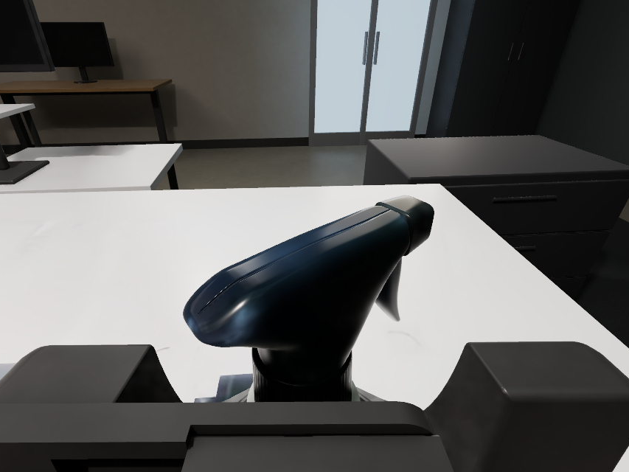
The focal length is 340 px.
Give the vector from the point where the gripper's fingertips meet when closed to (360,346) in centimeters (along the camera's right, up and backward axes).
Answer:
(6.3, -6.6, -27.2)

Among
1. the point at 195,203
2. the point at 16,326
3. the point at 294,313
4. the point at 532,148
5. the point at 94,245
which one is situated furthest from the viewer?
the point at 532,148

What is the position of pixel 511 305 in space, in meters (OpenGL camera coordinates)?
(0.282, -0.100, -0.503)

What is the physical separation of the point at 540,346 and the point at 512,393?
0.01 m

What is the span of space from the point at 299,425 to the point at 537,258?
5.166ft

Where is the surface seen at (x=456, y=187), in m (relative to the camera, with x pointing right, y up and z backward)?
(0.465, 0.160, -1.147)

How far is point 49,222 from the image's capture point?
2.232ft

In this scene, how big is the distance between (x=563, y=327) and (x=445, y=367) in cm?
19.2

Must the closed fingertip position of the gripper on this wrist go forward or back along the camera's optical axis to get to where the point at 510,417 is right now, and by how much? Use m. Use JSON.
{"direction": "back", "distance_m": 0.107}

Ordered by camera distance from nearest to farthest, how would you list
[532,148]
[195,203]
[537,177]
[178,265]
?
[178,265] < [195,203] < [537,177] < [532,148]

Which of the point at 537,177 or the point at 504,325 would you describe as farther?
the point at 537,177

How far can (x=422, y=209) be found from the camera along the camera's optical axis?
0.359ft

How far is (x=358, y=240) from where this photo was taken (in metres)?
0.09

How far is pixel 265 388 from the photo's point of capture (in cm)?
9.7

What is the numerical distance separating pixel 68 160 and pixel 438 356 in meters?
1.18

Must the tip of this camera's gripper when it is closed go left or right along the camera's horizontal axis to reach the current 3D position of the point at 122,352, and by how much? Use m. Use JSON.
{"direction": "left", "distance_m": 0.023}

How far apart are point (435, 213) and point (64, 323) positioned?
0.70 metres

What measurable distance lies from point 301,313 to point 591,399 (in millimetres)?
52

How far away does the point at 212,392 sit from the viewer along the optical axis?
1.185 feet

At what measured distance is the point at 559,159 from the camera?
4.333ft

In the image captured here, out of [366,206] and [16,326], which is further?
[366,206]

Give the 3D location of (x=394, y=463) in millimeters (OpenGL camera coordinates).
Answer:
(8, -25, -37)

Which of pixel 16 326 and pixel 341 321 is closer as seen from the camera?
pixel 341 321

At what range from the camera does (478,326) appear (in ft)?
1.52

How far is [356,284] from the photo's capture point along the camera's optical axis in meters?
0.09

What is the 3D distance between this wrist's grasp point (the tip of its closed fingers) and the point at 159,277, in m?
0.45

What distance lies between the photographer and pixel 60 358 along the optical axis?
4.8 centimetres
